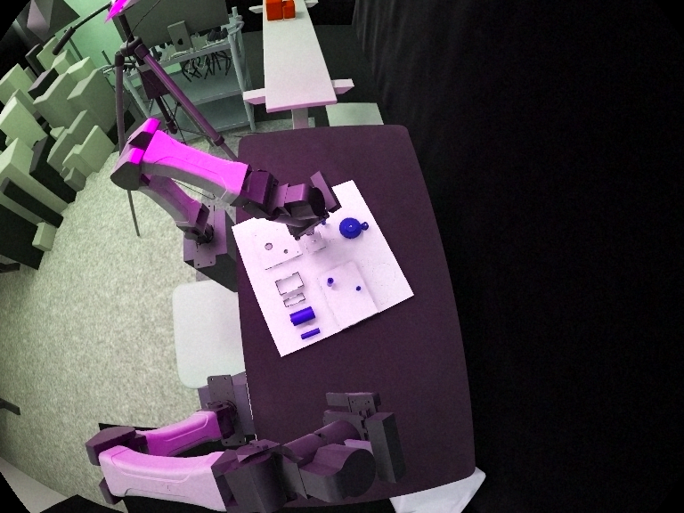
### If you stretched a string from the red box at column 283, row 8 straight to the stand at column 176, row 93, how long would it be?
82.8 cm.

### How far does the spot at column 156, row 249 sit from the spot at column 469, row 458?
185.7 cm.

### Distance from camera to the red box at column 283, row 8 minus distance to the stand at column 176, row 93: what is it?
31.5 cm.

